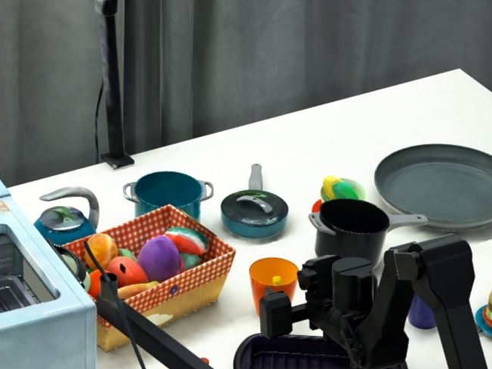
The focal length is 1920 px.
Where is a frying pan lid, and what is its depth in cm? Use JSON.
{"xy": [243, 201], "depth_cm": 322.3}
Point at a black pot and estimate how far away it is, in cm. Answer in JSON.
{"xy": [342, 238], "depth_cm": 304.9}
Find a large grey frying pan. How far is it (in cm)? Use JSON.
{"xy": [447, 173], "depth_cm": 336.2}
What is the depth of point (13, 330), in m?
2.612
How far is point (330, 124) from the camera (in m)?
3.505
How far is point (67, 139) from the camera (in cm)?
381.1
